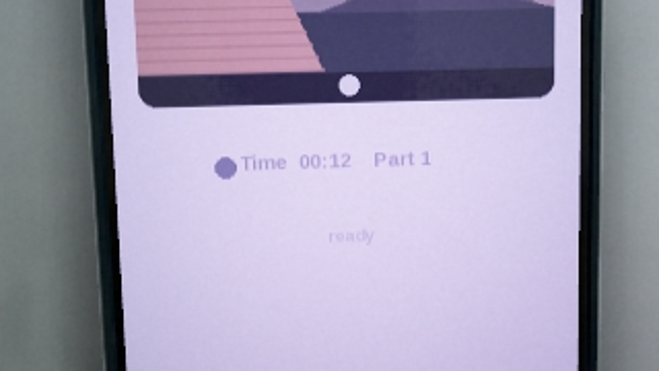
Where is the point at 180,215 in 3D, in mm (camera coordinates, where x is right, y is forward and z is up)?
(-22, 136, -4)

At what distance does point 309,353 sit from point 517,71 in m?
0.052

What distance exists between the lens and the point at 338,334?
13.8 cm

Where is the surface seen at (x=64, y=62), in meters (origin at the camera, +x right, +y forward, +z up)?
(-0.040, 0.142, 0.019)

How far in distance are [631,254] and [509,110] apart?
3.3 cm

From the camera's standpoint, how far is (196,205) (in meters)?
0.136

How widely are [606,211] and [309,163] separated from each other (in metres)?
0.049

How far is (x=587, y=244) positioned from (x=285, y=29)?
55 mm

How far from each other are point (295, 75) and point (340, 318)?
3.7 centimetres

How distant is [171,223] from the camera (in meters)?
0.136

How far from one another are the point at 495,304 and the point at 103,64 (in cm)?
6.7

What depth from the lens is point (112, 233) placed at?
136mm

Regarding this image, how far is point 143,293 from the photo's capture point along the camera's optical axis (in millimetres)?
137

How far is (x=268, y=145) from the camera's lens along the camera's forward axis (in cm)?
13.5

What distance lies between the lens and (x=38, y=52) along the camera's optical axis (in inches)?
5.57

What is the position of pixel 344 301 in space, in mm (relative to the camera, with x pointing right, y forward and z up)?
(2, 138, -17)

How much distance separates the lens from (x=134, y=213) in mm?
136

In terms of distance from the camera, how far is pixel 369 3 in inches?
5.22
